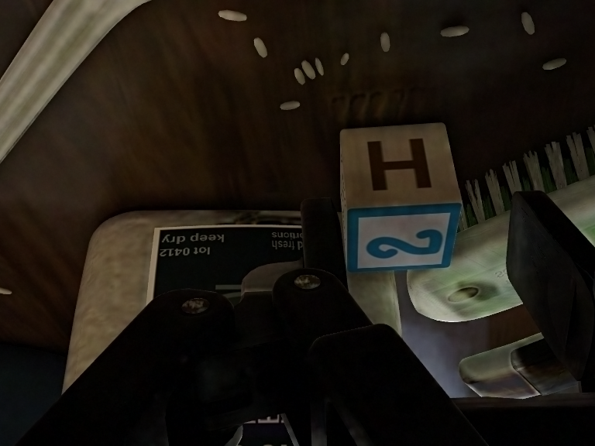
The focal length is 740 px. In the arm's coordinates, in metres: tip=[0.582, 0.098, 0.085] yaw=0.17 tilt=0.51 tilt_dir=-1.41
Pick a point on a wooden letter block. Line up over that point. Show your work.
Wooden letter block: at (406, 186)
Spot straight below the gripper: (395, 85)
Offset right in the picture ~ 0.001 m
Offset up in the picture ~ -0.013 m
Picture right, in the arm's axes = (cos(yaw), sin(yaw)) = (cos(0.17), sin(0.17)) = (0.986, 0.169)
Picture up, in the arm's axes = (-sin(yaw), cos(yaw)) = (-0.169, 0.986)
Move = offset right * picture right + offset up * picture up = 0.001 * (0.986, 0.169) + (-0.013) * (-0.169, 0.986) = (0.003, -0.013) m
Goal = tip + move = (0.582, 0.098) + (0.003, -0.013) = (0.585, 0.085) m
Distance to move = sqrt(0.003**2 + (-0.013)**2) = 0.013 m
Lined up to begin with (within 0.02 m)? 0.013 < 0.02, so yes
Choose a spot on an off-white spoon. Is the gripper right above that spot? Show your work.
Off-white spoon: at (10, 110)
Spot straight below the gripper: (395, 85)
Offset right in the picture ~ -0.104 m
Offset up in the picture ~ -0.001 m
Picture right, in the arm's axes = (cos(yaw), sin(yaw)) = (cos(0.17), sin(0.17)) = (0.986, 0.169)
Picture up, in the arm's axes = (-sin(yaw), cos(yaw)) = (-0.169, 0.986)
Move = offset right * picture right + offset up * picture up = -0.104 * (0.986, 0.169) + (-0.001) * (-0.169, 0.986) = (-0.102, -0.019) m
Goal = tip + move = (0.582, 0.098) + (-0.102, -0.019) = (0.480, 0.079) m
Distance to move = sqrt((-0.102)**2 + (-0.019)**2) = 0.104 m
Lined up (within 0.02 m)? 0.104 >= 0.02, so no
